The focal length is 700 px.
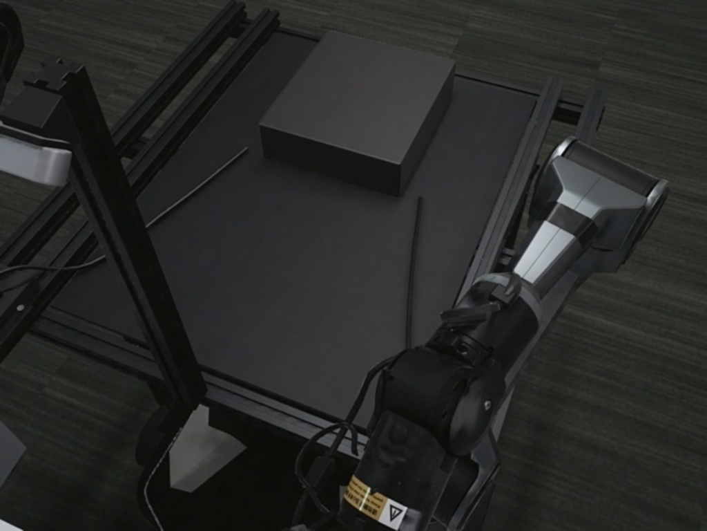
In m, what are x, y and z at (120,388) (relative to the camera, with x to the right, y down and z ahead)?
(-0.565, 0.297, 1.694)

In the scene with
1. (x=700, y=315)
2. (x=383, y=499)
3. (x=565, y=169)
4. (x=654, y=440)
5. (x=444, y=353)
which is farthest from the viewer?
(x=700, y=315)

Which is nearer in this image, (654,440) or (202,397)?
(202,397)

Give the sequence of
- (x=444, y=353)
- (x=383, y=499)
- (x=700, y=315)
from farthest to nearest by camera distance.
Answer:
1. (x=700, y=315)
2. (x=444, y=353)
3. (x=383, y=499)

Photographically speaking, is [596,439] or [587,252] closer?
[587,252]

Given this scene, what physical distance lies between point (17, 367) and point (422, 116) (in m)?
1.25

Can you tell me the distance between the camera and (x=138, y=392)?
1.69 metres

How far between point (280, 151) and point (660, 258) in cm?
128.2

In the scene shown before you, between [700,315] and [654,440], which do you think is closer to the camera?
[654,440]

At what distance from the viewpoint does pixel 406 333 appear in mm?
898

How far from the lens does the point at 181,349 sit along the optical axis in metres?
0.77

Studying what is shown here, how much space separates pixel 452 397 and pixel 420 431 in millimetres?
29

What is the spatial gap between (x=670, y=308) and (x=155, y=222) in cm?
138.1

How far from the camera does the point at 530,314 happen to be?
480 millimetres

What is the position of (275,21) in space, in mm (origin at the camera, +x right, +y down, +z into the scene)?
(-147, -460, 1320)

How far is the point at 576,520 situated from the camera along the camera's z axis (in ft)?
4.89

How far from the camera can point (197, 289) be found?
95.0cm

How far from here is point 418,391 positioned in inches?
17.47

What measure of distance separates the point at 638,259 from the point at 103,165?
5.529 ft

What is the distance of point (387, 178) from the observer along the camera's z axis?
1.02 meters

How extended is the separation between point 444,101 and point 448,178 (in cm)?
15.5

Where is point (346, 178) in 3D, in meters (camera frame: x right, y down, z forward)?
(-0.011, -0.132, 1.061)

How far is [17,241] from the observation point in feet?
3.22
